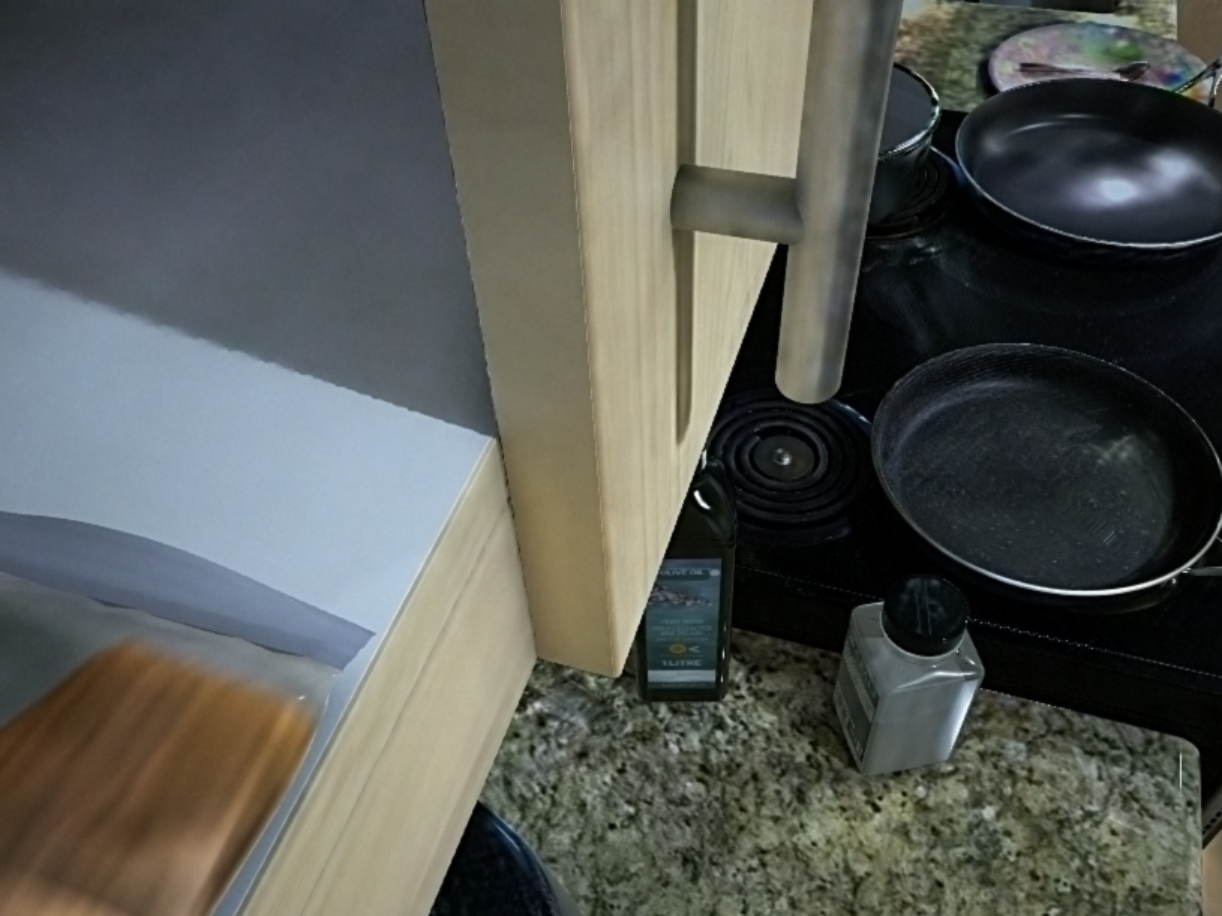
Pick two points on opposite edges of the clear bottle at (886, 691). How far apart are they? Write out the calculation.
Actual size ≈ 10.3 cm
Endpoints: (836, 680), (969, 709)
Apparent size = √((969 − 836)² + (709 − 680)²) = 136 px
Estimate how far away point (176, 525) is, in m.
0.169
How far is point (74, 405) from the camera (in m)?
0.188
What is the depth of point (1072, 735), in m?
0.836
